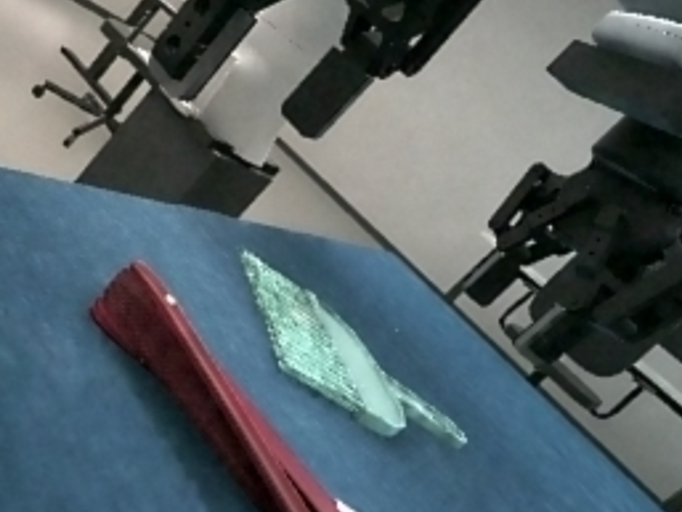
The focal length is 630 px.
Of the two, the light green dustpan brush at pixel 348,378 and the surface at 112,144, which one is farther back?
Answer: The surface at 112,144.
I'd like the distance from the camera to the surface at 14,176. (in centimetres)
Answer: 29.2 cm.
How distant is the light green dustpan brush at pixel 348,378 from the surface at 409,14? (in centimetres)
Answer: 25.8 cm.
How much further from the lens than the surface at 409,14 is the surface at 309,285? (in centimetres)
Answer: 32.5 cm.
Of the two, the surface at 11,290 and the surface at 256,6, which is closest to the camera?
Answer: The surface at 256,6.
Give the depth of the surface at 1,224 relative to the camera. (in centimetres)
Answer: 25.4 cm.
